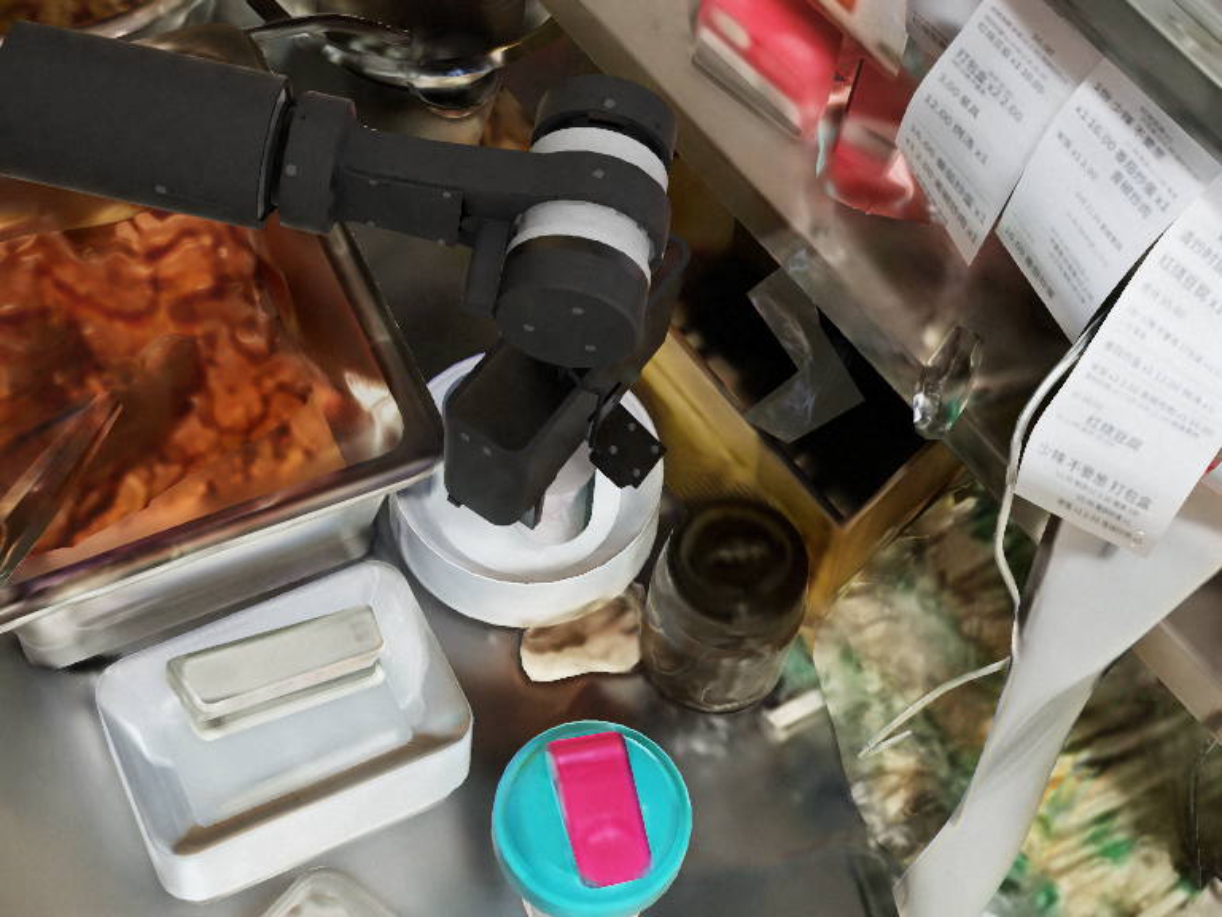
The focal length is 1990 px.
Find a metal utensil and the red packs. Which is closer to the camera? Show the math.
Metal utensil: at (66, 451), depth ≈ 104.6 cm
Red packs: at (796, 56), depth ≈ 91.3 cm
Depths: 91.3 < 104.6
Answer: red packs
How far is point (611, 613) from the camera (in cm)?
110.4
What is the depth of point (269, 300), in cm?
119.6
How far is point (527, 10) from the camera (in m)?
1.335
